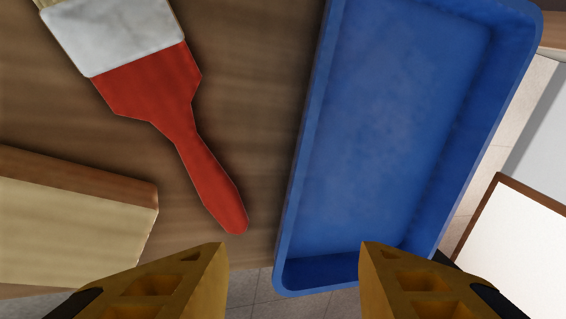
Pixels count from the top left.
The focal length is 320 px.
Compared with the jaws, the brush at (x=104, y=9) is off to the left.
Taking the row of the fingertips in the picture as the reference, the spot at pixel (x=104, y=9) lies above it.
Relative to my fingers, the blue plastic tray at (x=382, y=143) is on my right.
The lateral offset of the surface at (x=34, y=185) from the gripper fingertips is 4.7 inches left.
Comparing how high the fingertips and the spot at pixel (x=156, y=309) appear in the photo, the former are higher.
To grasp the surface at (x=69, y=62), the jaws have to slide left.
